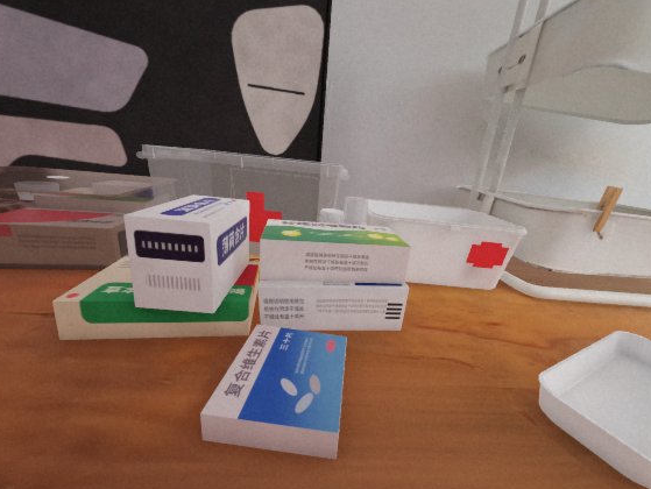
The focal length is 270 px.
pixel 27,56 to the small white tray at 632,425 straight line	93 centimeters
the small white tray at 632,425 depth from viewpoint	18 centimeters
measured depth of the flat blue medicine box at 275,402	16 centimeters
